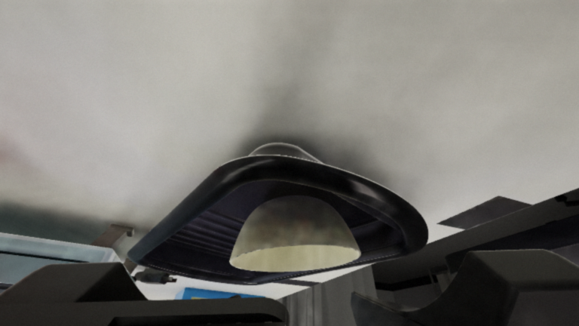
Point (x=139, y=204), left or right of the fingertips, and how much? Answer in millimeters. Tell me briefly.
Close to 128 millimetres left.
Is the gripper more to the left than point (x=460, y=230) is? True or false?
true
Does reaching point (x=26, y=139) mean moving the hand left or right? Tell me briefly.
Looks like left.
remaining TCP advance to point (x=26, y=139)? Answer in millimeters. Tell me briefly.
Close to 8 millimetres.
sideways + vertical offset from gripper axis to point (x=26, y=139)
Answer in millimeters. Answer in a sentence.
The gripper should go 150 millimetres left and 106 millimetres up.
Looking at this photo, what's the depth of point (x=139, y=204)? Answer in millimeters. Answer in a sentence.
The depth is 176 millimetres.
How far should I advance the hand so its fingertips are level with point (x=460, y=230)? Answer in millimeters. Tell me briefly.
Approximately 56 millimetres.
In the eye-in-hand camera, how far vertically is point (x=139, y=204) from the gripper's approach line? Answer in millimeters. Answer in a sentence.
Point (x=139, y=204) is 44 millimetres up.
